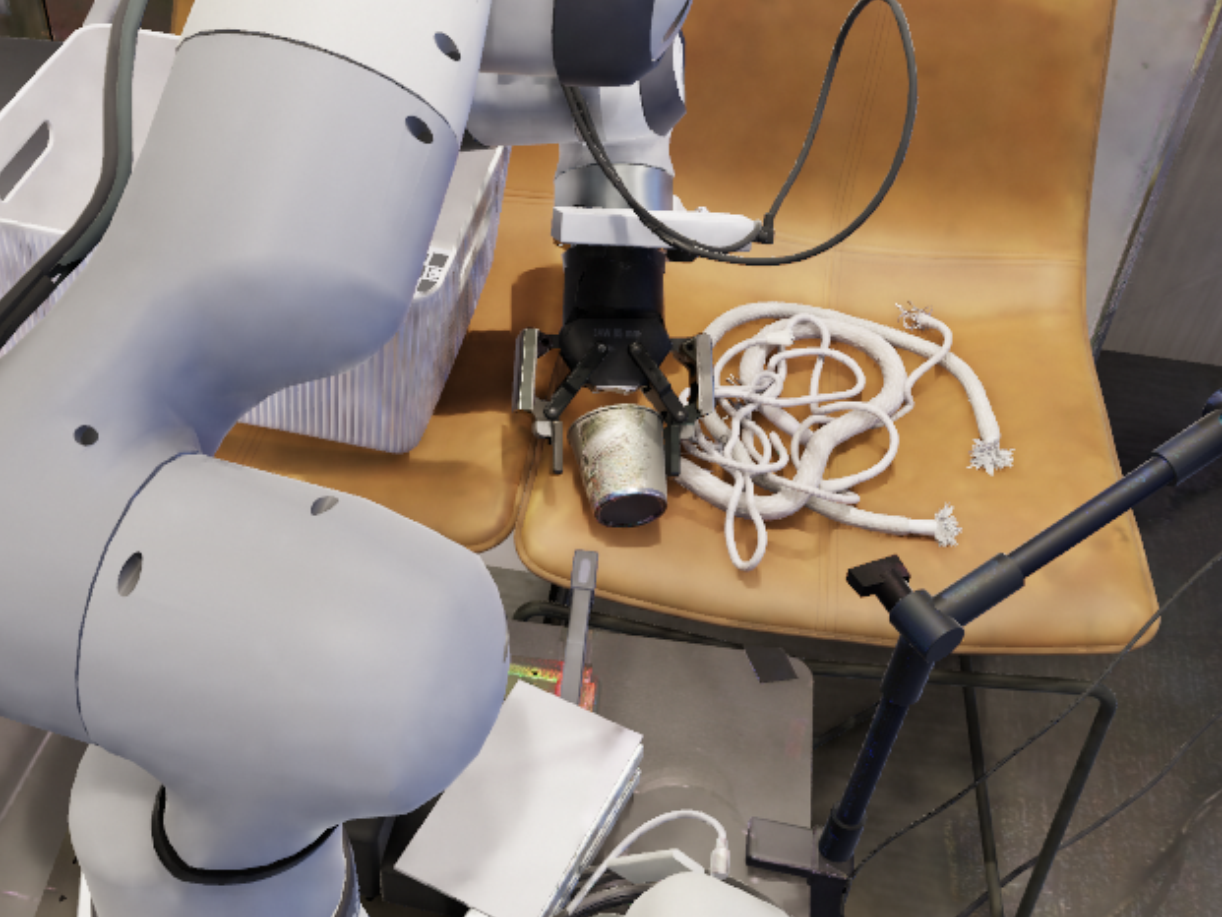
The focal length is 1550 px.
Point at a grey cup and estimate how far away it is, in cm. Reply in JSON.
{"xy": [620, 459], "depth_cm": 110.4}
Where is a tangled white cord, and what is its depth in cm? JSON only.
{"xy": [734, 471], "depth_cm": 116.3}
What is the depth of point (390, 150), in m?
0.539
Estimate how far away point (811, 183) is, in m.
1.357
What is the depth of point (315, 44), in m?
0.529
